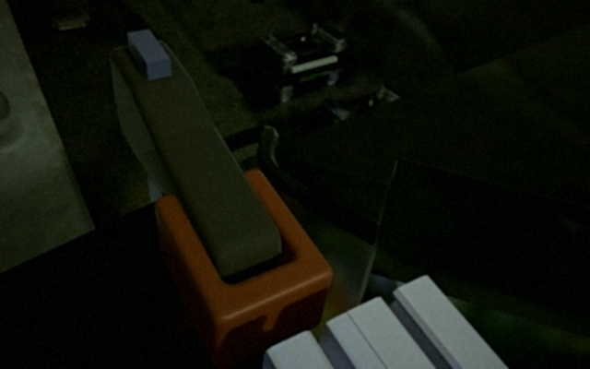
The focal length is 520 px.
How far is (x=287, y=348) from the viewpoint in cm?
9.0

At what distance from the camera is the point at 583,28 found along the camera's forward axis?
28.3 cm

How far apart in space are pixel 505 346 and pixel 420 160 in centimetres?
8.6

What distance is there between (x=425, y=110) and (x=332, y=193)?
0.066m

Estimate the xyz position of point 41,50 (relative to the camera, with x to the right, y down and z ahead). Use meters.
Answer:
(-0.766, -0.406, 1.580)

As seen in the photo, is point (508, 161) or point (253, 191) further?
point (508, 161)

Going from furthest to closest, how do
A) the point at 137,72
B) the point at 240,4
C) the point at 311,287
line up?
1. the point at 240,4
2. the point at 137,72
3. the point at 311,287

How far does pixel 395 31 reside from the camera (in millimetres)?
1871

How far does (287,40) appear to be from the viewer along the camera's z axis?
4.914 ft

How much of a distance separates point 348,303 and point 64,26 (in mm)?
1654

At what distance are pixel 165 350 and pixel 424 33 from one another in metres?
1.914

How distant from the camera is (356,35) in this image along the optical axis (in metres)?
1.826

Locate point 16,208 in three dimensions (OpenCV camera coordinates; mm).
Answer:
(-296, 26, 555)

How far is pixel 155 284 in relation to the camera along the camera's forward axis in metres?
0.141

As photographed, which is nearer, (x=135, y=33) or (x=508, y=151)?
(x=135, y=33)

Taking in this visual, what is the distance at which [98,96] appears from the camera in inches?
56.76

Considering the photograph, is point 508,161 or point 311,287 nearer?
point 311,287

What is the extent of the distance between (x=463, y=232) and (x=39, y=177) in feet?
1.875

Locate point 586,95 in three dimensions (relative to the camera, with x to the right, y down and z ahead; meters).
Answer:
(0.130, -0.040, 0.233)

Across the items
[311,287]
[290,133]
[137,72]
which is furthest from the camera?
[290,133]

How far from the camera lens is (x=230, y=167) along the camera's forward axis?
12.2 centimetres

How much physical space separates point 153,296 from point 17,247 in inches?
17.76

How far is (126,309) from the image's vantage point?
0.135m
